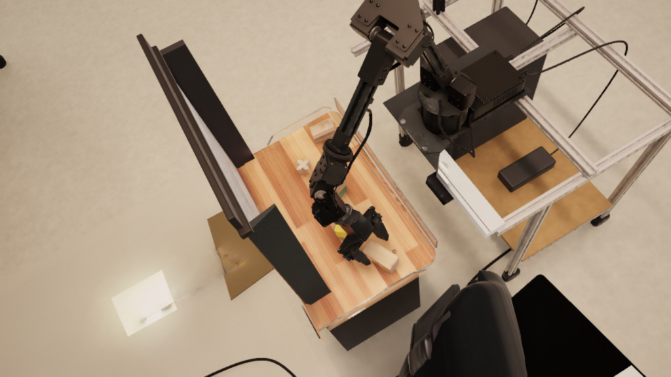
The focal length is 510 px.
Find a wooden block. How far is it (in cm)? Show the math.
Position in the image: (371, 249)
Opposite edges: (366, 246), (396, 266)
Span in the image = √((396 − 366)² + (266 − 246)²) = 36 px
Actual span ≈ 6.5 cm
Distance = focal length × actual span / span in the image = 510 × 6.5 / 36 = 92.1 cm
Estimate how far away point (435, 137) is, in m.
0.986
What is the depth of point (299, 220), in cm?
99.7
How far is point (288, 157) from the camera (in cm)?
106.5
